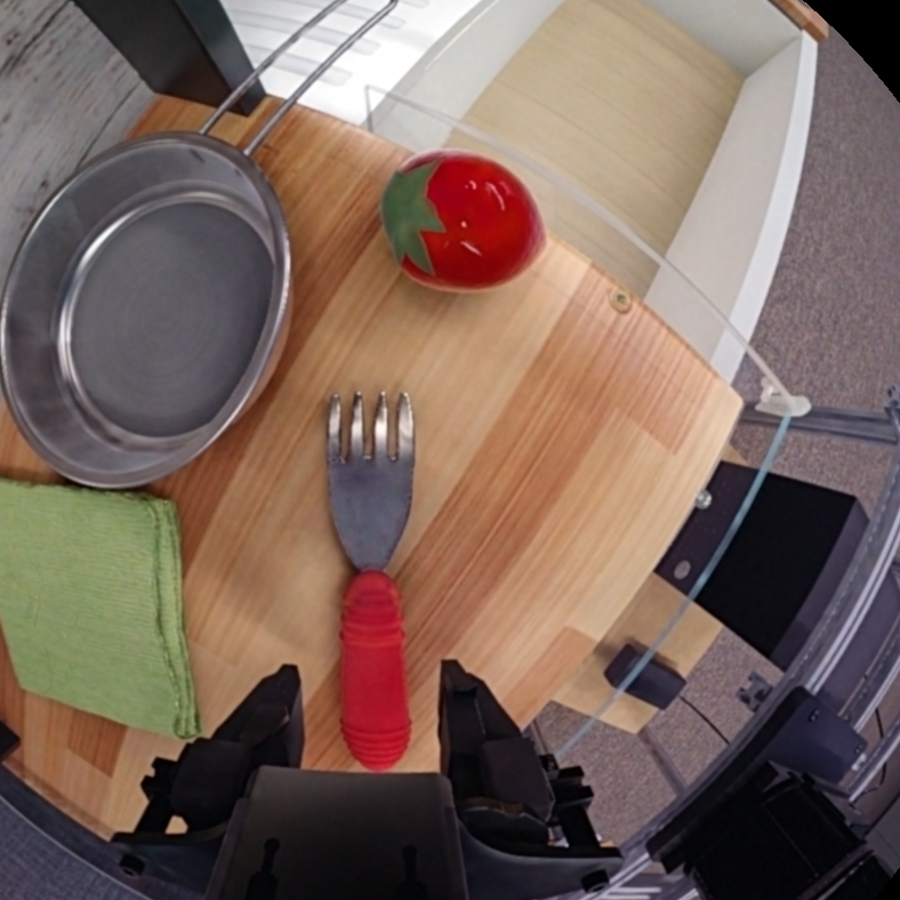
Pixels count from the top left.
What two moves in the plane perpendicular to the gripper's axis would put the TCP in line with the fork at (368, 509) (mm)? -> Left: 1 mm; up: 49 mm
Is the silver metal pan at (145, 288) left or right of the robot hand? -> Left
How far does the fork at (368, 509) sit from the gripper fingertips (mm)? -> 54 mm
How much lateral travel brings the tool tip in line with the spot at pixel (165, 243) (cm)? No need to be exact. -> Left: 7 cm
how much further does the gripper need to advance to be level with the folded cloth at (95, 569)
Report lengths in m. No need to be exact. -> 0.02 m
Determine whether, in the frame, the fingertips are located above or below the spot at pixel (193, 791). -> Above
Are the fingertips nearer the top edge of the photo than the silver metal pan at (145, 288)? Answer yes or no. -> No
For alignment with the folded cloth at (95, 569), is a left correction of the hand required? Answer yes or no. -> Yes
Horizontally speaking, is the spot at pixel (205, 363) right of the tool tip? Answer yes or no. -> No
